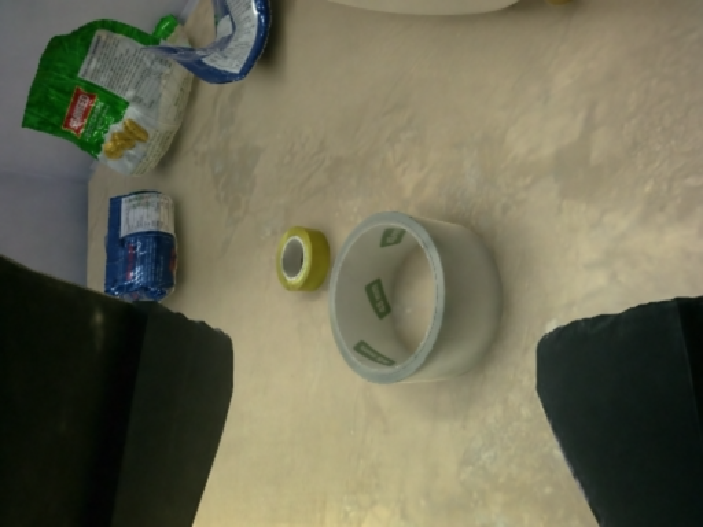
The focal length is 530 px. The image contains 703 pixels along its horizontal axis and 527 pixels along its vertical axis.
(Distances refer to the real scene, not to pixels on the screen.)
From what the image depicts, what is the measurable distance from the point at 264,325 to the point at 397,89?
0.737 feet

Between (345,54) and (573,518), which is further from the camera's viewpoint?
(345,54)

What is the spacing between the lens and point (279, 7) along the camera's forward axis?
19.25 inches

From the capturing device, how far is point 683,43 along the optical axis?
0.218 m

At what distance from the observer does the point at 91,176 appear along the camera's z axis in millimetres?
1035

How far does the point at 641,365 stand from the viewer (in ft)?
0.225

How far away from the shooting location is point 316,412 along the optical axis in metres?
0.388

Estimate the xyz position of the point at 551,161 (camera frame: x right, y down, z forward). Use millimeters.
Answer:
(97, -50, 259)

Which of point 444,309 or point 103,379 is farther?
point 444,309

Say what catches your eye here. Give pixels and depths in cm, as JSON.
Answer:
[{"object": "blue snack bag", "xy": [245, 44], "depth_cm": 48.7}, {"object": "dark blue chilli chip bag", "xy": [144, 268], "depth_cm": 57.9}]

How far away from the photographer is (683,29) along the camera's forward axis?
218 millimetres

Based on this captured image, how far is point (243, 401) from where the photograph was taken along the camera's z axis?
47.3cm

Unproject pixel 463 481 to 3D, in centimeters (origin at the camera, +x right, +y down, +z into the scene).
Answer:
(5.9, 11.5, 28.2)

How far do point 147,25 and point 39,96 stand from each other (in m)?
0.175

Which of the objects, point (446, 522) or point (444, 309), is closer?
point (444, 309)

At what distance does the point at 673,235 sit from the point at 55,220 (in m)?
1.050

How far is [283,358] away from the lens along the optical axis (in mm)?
429

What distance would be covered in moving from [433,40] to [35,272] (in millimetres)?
327
